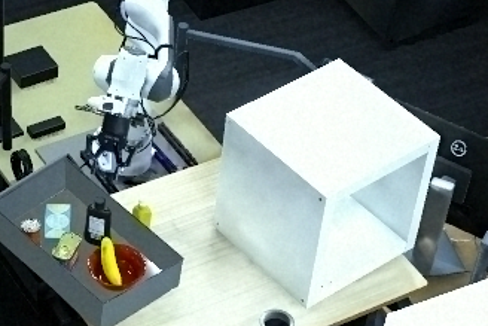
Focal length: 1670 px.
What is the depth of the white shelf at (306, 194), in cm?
452.9
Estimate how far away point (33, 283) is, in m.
5.671
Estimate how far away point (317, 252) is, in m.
4.344
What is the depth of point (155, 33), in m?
4.596
